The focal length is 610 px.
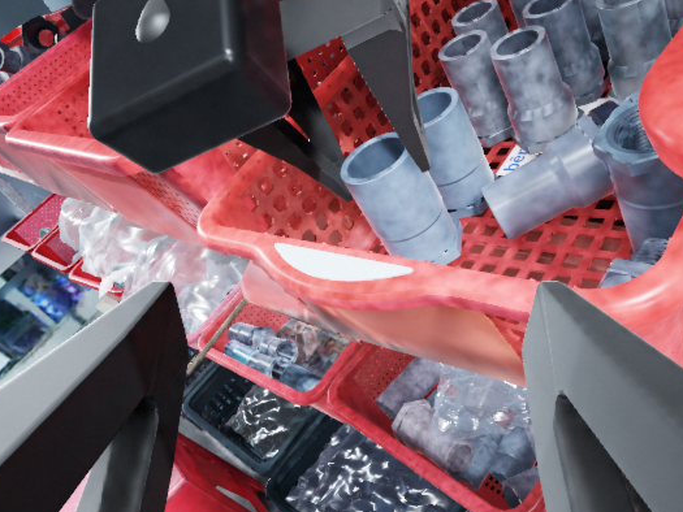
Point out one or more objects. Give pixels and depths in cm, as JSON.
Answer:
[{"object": "grey fitting", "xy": [534, 111], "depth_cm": 30.0}]

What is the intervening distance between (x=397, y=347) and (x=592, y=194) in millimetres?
104

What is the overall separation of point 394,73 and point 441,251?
0.305 ft

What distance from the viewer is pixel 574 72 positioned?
315 millimetres

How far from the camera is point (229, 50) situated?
121 mm

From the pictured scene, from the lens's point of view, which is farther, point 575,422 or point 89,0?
point 89,0

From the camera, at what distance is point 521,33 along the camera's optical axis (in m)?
0.299

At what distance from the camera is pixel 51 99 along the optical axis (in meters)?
0.496

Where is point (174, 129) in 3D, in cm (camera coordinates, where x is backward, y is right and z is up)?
(-13.5, -3.6, 2.8)

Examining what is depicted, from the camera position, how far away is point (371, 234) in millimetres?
338

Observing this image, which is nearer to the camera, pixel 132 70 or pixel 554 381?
pixel 554 381

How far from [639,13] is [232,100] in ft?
0.729

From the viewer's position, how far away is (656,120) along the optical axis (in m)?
0.122

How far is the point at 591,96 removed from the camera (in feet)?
1.053

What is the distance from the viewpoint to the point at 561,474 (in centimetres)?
7.3

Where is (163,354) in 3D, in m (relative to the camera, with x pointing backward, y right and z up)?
(-0.079, -0.023, -0.013)

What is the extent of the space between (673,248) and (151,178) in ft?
0.879

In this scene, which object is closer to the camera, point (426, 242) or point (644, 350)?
point (644, 350)
